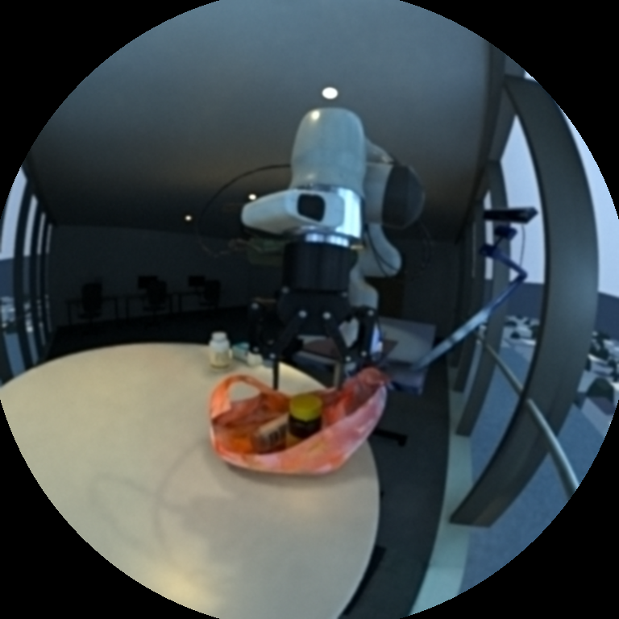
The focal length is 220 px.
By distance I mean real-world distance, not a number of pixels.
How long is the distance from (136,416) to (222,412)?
19.7cm

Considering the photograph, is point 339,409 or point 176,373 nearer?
point 339,409

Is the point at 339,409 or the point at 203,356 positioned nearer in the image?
the point at 339,409

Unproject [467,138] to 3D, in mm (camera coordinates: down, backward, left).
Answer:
(-1281, -1001, -1185)

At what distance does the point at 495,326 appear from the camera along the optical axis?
132.1 cm

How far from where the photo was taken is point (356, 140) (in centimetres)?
18.6

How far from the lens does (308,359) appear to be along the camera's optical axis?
0.73 m

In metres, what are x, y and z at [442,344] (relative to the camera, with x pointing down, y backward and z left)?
(0.110, -0.603, -0.417)

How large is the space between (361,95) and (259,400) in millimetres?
1626

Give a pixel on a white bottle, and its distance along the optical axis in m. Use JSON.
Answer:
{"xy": [219, 351], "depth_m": 0.534}

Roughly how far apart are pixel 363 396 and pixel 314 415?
0.10 meters

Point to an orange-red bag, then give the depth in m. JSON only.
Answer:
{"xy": [338, 424], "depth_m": 0.225}

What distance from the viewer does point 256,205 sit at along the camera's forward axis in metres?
0.17

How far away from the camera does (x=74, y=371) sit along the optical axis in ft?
1.12

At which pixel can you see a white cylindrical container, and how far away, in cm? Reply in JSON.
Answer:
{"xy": [265, 433], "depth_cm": 27.8}

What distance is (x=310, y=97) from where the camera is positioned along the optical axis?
963 mm

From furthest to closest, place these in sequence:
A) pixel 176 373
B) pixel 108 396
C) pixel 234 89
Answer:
pixel 234 89 > pixel 176 373 > pixel 108 396

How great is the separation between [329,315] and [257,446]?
0.22 meters

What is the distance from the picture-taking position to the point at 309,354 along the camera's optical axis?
778mm

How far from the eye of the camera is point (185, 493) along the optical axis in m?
0.18
